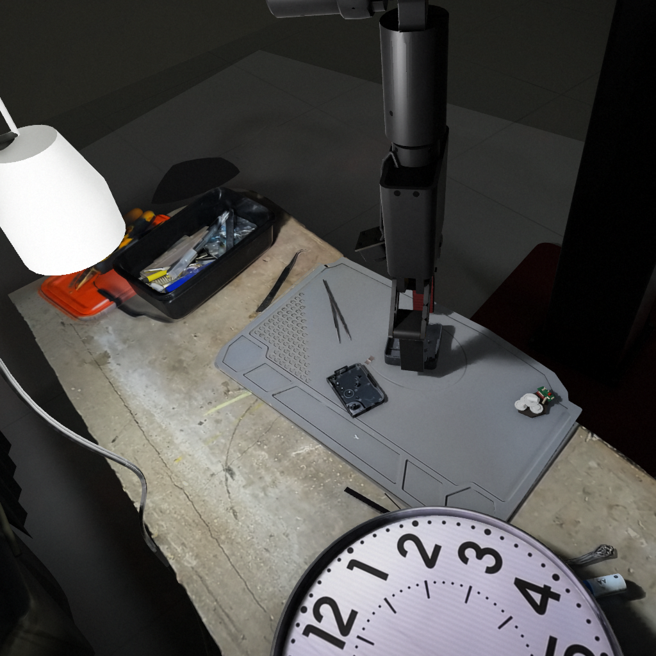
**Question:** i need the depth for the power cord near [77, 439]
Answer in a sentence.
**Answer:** The camera is 41.4 cm from the power cord near [77, 439].

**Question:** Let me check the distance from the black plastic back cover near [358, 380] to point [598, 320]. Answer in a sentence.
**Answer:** I get 68.8 cm.

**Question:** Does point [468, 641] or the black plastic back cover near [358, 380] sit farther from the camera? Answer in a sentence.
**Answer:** The black plastic back cover near [358, 380] is further.

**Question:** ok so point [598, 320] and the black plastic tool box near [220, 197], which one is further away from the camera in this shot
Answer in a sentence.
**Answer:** Point [598, 320] is more distant.

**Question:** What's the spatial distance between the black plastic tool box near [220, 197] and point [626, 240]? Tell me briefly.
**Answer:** Close to 65.8 cm.

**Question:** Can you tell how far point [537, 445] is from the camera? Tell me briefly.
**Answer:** 56.7 cm or so.

